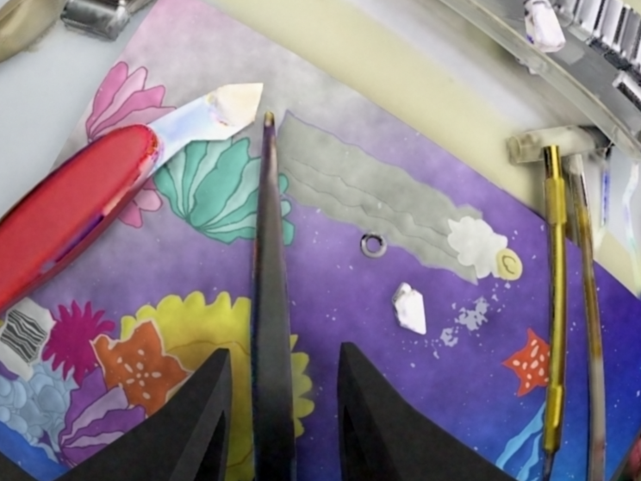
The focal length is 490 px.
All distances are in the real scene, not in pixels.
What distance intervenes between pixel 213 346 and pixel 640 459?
148 mm

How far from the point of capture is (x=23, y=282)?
0.116 metres

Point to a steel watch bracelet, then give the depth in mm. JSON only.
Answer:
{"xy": [588, 5], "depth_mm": 123}

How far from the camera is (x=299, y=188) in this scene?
130 mm

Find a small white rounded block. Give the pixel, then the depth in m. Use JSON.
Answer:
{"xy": [536, 23], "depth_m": 0.121}

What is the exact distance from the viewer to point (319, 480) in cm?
13.3

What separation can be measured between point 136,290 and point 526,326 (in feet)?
0.366

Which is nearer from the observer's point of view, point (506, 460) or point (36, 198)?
point (36, 198)

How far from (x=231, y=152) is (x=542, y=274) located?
9.6cm

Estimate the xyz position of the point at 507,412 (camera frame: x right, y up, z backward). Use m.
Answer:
(0.057, -0.052, -0.136)

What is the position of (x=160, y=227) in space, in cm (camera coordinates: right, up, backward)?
(-4.3, 0.3, -12.8)

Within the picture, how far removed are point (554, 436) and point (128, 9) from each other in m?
0.185

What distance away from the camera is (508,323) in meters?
0.135

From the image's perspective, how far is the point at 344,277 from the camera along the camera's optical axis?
0.432ft

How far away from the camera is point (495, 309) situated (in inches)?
5.31

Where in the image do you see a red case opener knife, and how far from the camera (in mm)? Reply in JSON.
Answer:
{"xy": [125, 151], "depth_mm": 116}

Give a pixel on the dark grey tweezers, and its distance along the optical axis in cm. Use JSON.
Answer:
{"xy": [270, 250], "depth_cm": 12.5}

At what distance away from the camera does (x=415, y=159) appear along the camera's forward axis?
0.132 metres

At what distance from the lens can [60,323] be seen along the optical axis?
0.415 feet
